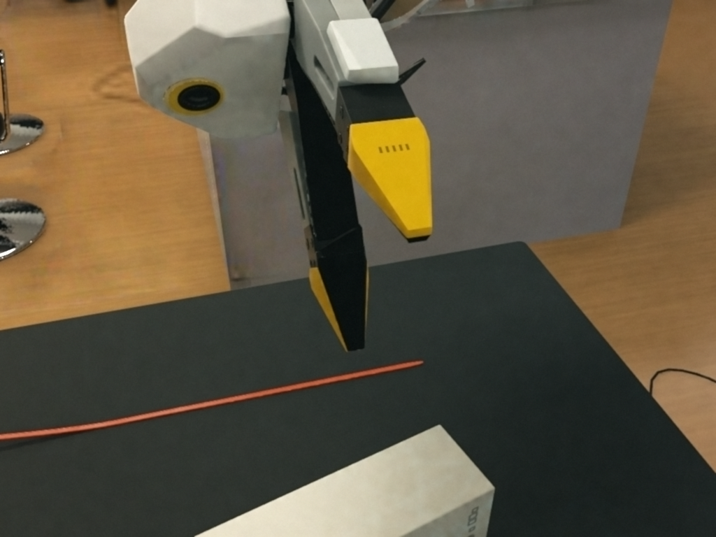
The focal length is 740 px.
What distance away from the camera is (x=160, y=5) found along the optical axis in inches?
12.99

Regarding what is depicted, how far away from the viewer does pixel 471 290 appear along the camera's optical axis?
80.3cm

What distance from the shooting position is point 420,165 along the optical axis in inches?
10.61

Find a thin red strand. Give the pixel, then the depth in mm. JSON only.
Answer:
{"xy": [264, 393], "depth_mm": 679}

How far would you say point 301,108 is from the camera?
0.368 m

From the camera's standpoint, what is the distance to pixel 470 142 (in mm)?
1934

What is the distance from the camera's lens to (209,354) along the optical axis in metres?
0.724

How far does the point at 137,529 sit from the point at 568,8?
162.1cm

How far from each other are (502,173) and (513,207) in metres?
0.124

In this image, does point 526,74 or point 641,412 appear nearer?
point 641,412

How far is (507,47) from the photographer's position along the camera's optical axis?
180.6 centimetres

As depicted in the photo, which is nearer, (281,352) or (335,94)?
(335,94)

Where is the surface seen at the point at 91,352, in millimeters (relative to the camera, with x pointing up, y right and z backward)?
(-82, -262, -729)

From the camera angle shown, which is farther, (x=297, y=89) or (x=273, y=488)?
(x=273, y=488)

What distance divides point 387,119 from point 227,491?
0.410m

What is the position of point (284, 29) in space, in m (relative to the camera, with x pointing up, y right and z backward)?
(0.103, -0.032, -0.319)

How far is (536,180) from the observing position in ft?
6.757

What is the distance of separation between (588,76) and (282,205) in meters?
0.855
